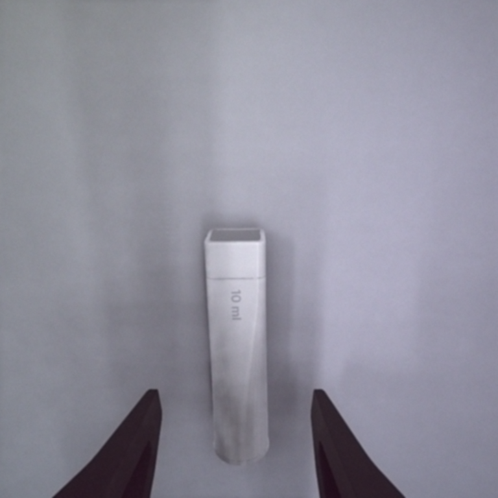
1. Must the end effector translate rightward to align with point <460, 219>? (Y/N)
Y
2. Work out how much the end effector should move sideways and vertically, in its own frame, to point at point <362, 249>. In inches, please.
right: 1.8 in / up: 1.5 in
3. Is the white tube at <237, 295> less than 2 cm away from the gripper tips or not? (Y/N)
N
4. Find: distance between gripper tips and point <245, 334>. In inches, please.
around 0.9 in
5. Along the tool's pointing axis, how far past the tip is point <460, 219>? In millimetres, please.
around 38 mm
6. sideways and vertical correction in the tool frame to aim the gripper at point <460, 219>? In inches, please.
right: 3.2 in / up: 1.9 in
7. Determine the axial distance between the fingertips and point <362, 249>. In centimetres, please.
around 3.6 cm
